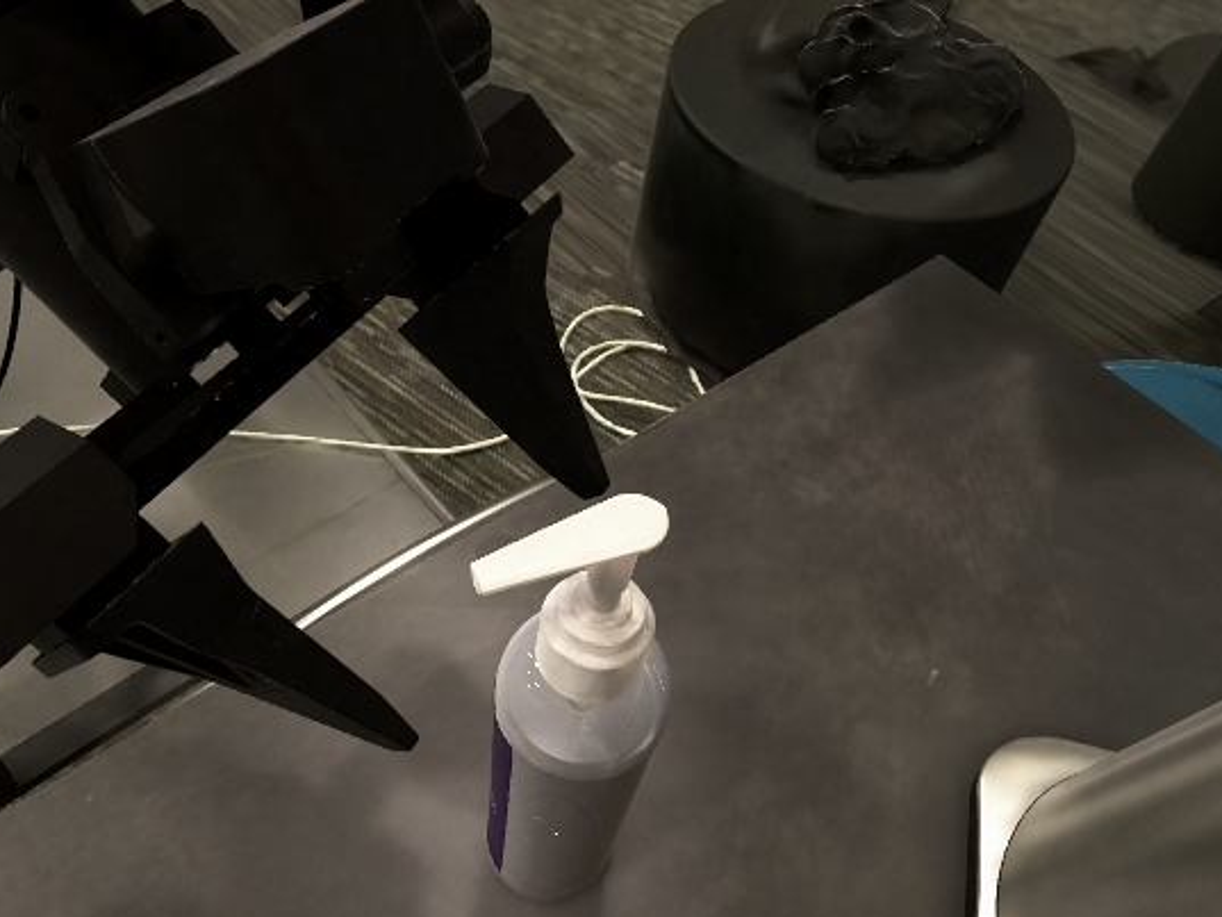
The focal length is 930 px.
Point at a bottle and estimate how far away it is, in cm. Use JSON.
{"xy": [592, 781], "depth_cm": 24.0}
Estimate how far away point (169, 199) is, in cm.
15.1
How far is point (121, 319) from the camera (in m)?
0.184
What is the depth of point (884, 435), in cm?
50.2
